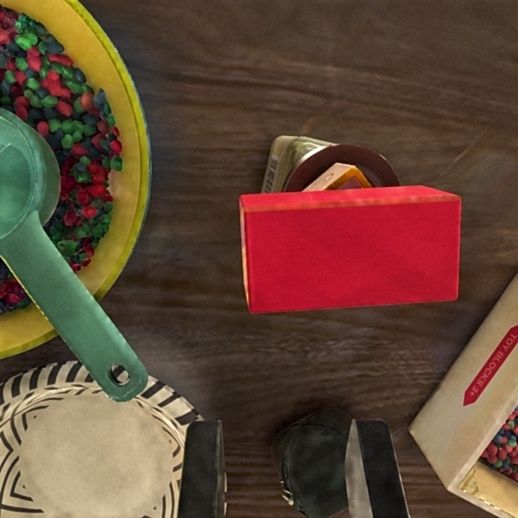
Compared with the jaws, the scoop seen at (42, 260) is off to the left.
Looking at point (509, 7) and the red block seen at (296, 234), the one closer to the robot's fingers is the red block seen at (296, 234).
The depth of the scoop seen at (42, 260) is 9.1 inches.
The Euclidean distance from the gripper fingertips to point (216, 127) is 8.5 inches.
